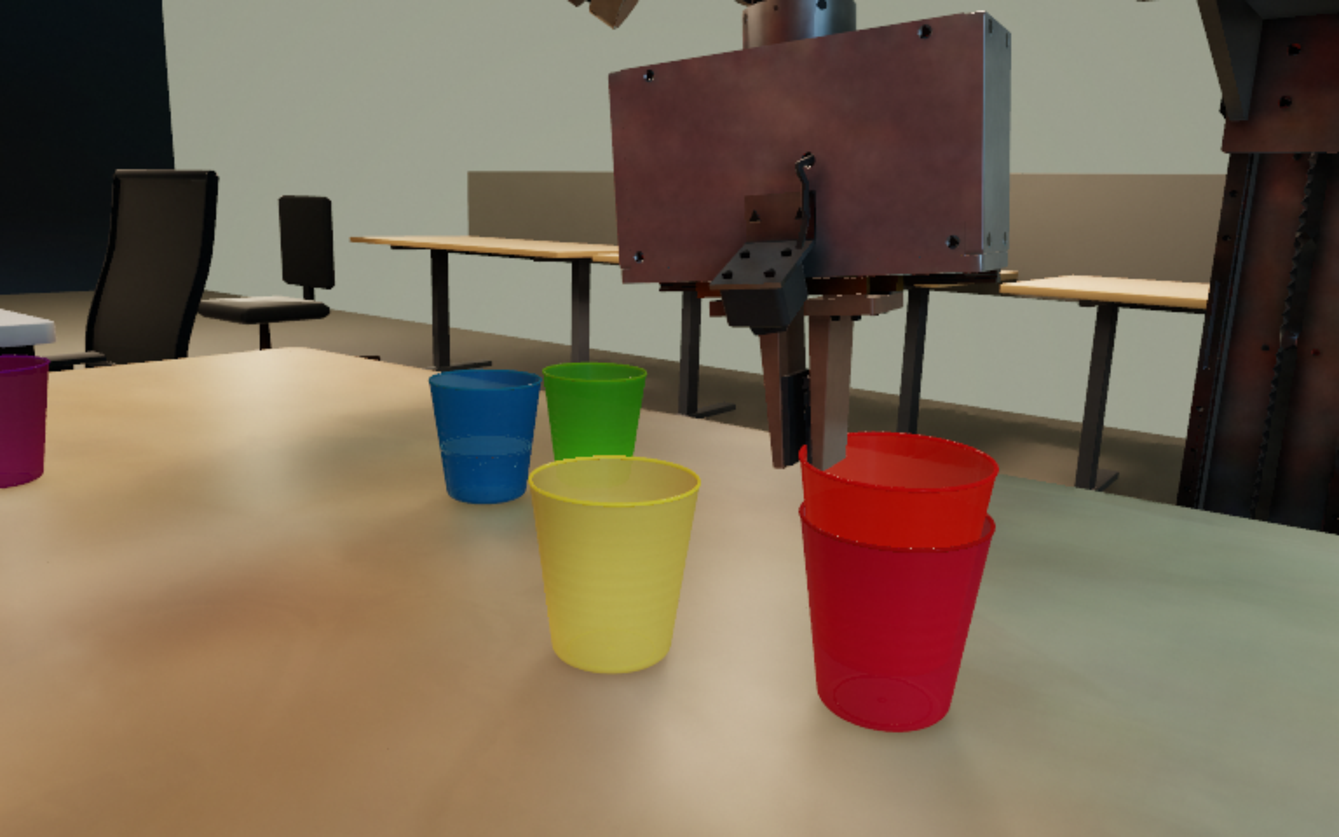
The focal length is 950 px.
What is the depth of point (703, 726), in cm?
37.1
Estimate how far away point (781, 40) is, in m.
0.337
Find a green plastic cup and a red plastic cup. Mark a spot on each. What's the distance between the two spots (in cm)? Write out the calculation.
Green plastic cup: at (595, 405), depth ≈ 65.1 cm
Red plastic cup: at (870, 616), depth ≈ 35.2 cm
Gap in the image plane ≈ 15.0 cm
Depth gap = 65.1 − 35.2 = 29.9 cm
Distance = √(gap in the image plane² + depth gap²) = √(15.0² + 29.9²) = 33.5 cm
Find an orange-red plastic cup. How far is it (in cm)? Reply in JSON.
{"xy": [923, 476], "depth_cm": 40.0}
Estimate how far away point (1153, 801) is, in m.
0.332
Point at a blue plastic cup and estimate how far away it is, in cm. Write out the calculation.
Position in the image: (496, 464)
Opposite edges: (438, 436), (533, 436)
Size in pixels = 533 − 438 = 95 px
True size ≈ 6.2 cm
Depth = focal length × true size / size in pixels = 950 × 6.2 / 95 = 62.0 cm
